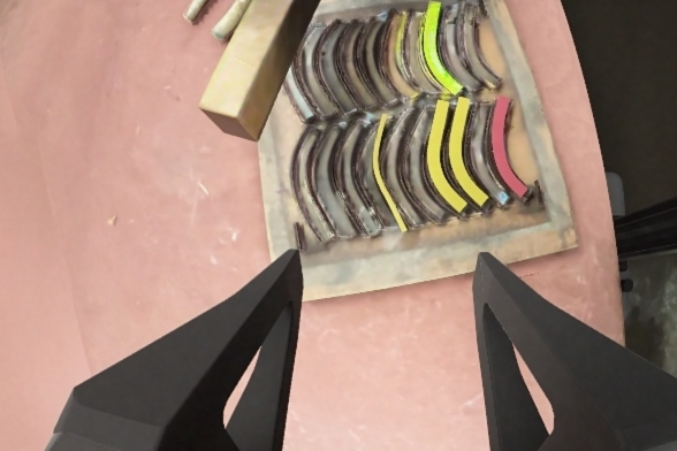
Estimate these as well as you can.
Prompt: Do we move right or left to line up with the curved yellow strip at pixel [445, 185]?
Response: right

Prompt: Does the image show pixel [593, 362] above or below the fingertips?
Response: Below.

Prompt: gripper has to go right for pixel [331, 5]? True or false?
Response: False.

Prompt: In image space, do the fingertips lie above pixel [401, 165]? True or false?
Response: False.

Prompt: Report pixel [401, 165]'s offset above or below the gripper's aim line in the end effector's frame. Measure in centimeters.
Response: down by 6.2

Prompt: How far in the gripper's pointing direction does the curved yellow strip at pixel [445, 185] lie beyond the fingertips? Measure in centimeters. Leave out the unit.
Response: 16.3

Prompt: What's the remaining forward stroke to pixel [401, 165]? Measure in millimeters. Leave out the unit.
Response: 174

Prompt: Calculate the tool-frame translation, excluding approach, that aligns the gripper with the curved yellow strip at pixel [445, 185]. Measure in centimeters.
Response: right by 3.9, down by 7.2

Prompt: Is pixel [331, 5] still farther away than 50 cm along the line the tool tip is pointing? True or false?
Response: False.

